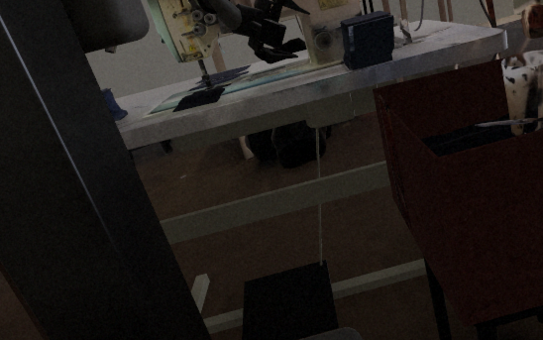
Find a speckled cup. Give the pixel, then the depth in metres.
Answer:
(538, 90), 0.563 metres

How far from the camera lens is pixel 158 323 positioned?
445mm

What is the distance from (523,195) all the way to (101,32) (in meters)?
0.543

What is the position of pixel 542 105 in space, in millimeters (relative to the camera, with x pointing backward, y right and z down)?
(-575, 477, -113)

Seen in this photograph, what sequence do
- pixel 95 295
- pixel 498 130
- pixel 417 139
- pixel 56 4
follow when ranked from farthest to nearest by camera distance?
pixel 498 130
pixel 417 139
pixel 95 295
pixel 56 4

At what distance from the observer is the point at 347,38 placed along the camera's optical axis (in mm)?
684

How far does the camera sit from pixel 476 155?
16.40 inches

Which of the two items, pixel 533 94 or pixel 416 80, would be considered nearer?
pixel 533 94

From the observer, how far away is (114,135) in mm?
434

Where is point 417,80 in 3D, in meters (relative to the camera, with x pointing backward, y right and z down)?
(-0.736, 0.317, -0.193)

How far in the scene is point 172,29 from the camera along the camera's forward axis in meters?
0.832

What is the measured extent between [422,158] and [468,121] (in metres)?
0.383

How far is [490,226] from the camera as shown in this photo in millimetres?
457

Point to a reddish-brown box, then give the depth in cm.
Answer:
(536, 234), 45.9 cm

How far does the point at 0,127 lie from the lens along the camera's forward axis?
0.347 meters

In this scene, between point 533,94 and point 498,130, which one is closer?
point 533,94

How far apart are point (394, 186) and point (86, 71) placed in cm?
61.2

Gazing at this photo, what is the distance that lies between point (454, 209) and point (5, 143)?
1.530 ft

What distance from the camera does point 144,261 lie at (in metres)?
0.442
